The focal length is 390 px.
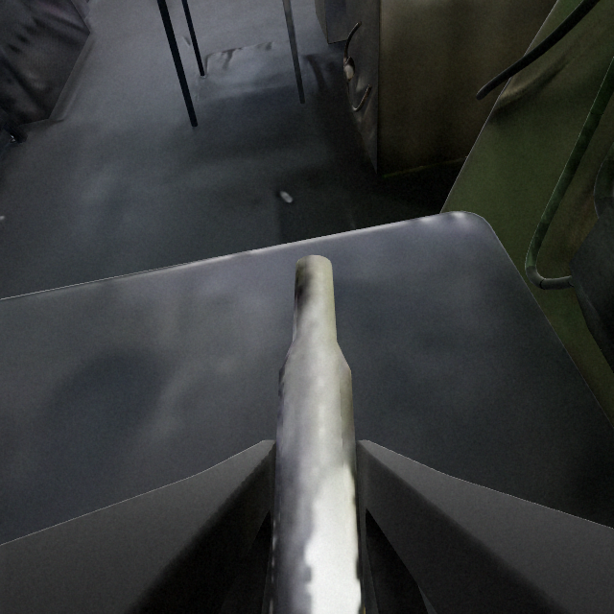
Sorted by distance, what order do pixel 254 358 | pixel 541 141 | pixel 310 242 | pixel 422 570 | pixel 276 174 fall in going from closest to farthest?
1. pixel 422 570
2. pixel 254 358
3. pixel 310 242
4. pixel 541 141
5. pixel 276 174

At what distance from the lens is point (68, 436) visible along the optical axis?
194 mm

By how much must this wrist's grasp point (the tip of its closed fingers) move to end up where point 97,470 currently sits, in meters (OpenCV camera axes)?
(-0.100, 0.041, 0.098)

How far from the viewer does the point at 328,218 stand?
3.530 feet

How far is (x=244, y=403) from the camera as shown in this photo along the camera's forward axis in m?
0.191

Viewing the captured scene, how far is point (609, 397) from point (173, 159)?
1.384 m

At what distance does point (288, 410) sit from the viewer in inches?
3.17

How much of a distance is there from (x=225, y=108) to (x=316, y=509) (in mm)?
1686

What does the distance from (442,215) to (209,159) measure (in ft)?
4.059

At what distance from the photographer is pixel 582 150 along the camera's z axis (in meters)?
0.234

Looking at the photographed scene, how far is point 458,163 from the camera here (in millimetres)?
1136

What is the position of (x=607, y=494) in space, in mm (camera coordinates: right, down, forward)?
(115, 72, 149)

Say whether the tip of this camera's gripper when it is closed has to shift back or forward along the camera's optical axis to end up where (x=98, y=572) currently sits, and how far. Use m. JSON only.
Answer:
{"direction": "back", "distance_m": 0.060}

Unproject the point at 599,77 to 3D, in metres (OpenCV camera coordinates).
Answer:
(0.223, -0.175, 0.298)

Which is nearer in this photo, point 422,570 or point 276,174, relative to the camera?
point 422,570

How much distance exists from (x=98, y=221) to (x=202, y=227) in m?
0.360

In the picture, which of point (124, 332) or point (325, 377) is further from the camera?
point (124, 332)

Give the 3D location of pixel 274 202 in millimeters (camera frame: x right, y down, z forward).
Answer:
(-94, -305, 1146)

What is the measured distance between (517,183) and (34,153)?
1.755 metres

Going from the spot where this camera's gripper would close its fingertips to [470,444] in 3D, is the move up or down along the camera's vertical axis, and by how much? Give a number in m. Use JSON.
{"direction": "down", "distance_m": 0.024}

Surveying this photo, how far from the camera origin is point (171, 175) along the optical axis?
4.275ft

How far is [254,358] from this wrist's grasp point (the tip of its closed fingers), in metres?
0.125

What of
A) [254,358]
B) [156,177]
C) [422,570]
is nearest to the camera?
[422,570]

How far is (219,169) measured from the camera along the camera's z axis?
1285 mm

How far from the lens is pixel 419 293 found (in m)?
0.215

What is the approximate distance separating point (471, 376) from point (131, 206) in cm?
127.0
